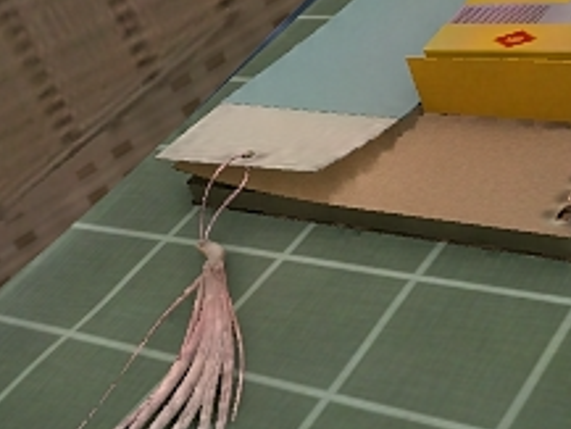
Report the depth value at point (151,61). 0.673 m
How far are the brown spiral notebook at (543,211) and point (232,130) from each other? 0.124 m
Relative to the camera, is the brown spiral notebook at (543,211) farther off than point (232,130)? No
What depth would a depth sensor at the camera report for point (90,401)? 0.344 m
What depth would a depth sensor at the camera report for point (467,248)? 0.341 m
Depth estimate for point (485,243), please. 0.336 m
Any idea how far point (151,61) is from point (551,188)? 0.379 m
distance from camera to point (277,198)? 0.382 m
